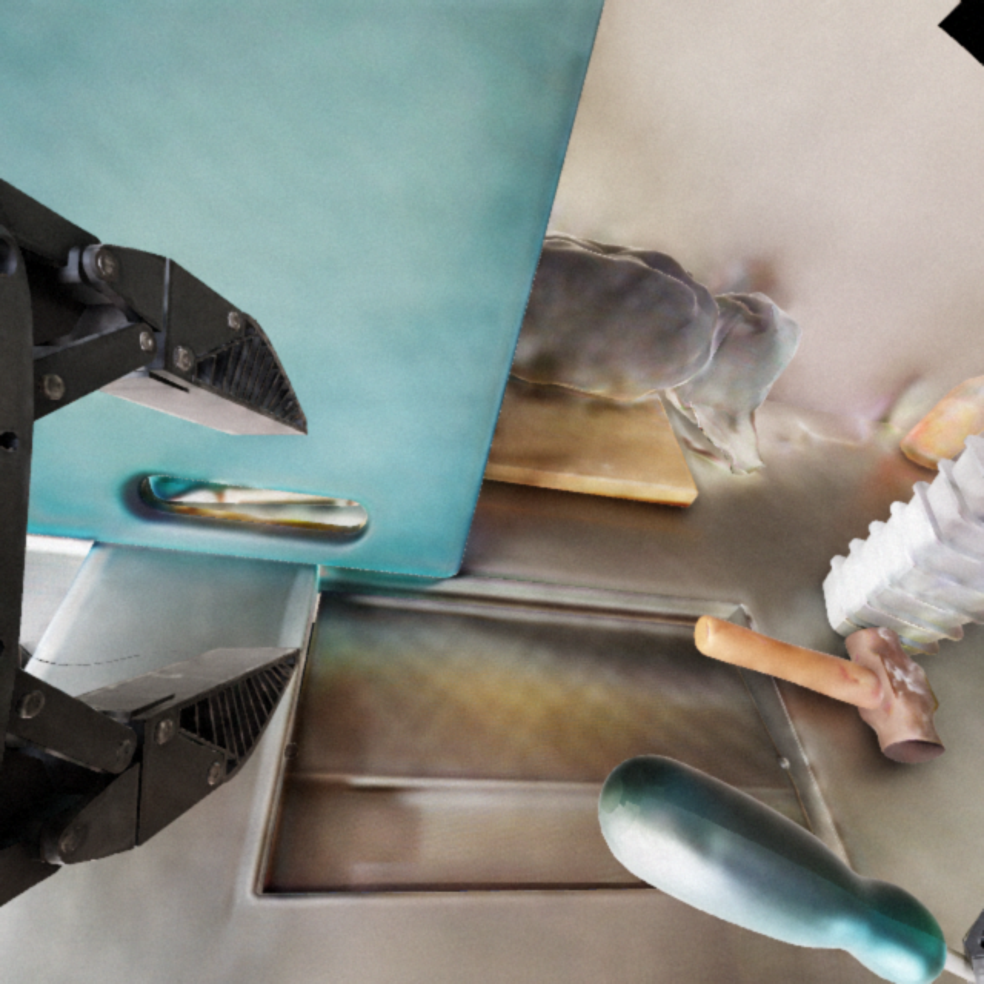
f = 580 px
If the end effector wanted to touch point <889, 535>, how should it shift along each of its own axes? right: 324mm; up: 2mm; forward: 238mm
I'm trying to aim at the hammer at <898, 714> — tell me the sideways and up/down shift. right: 301mm; down: 106mm
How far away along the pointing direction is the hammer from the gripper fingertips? 196mm
